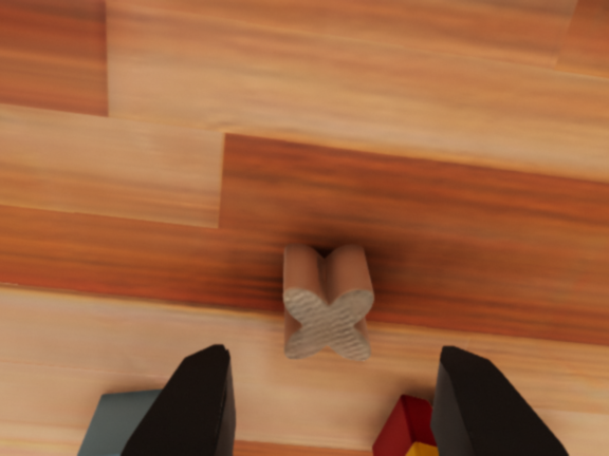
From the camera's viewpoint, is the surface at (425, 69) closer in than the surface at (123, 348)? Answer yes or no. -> Yes.
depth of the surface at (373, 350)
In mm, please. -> Around 189 millimetres.
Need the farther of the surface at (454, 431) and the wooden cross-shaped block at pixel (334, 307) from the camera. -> The wooden cross-shaped block at pixel (334, 307).
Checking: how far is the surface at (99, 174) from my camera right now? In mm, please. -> Around 157 millimetres.
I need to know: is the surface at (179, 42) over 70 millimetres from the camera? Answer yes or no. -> Yes.
